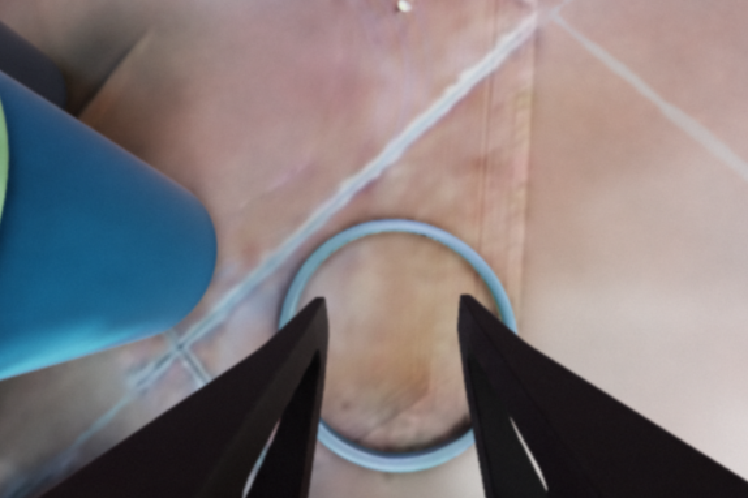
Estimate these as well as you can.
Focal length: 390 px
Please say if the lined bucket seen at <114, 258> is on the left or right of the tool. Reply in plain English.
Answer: It's left for the lined bucket seen at <114, 258>.
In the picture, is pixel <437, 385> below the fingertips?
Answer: Yes.
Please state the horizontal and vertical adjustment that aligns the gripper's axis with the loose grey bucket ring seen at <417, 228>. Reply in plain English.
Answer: Aligning the claw with the loose grey bucket ring seen at <417, 228> in the gripper's own frame takes 31 millimeters to the right and 140 millimeters down.
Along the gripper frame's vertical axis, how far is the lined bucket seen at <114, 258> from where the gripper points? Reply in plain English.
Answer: The up/down move of the end effector in its own frame that lines it up with the lined bucket seen at <114, 258> is 86 millimeters down.
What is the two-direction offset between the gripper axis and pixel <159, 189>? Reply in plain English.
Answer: To line the gripper up with pixel <159, 189> in its own frame, it should move 220 millimeters to the left and 72 millimeters down.
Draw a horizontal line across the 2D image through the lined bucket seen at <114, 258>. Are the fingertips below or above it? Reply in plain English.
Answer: The fingertips appear below the lined bucket seen at <114, 258> in the 2D image.
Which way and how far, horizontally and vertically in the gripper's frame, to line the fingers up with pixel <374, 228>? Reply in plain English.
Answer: To line the gripper up with pixel <374, 228> in its own frame, it should move 18 millimeters to the left and 142 millimeters down.
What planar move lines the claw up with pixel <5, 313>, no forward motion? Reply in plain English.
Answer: Move 222 millimeters to the left and 74 millimeters down.
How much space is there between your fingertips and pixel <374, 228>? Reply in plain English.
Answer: roughly 329 millimeters
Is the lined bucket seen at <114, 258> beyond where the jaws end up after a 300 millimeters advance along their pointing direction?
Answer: no
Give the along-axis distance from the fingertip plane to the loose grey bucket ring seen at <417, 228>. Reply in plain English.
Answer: That'd be 291 millimeters.
